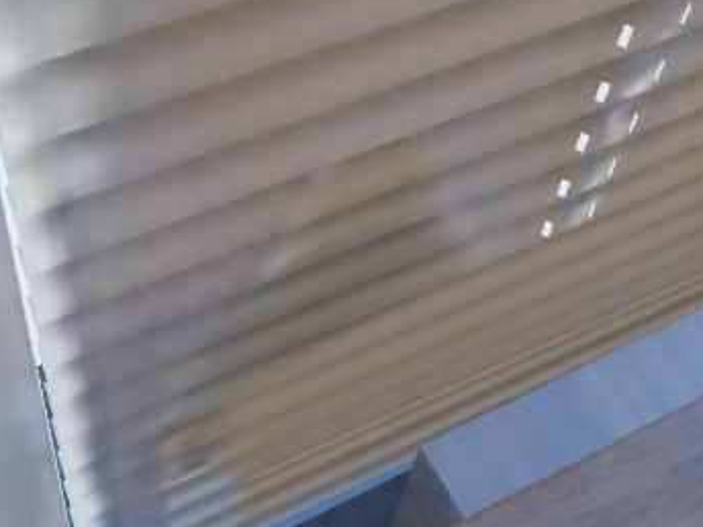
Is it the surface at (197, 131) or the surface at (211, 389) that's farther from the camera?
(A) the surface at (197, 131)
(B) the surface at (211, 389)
B
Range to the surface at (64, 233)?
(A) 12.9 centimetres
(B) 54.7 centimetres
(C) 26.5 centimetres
C
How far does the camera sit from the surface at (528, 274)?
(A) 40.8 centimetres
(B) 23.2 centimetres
A
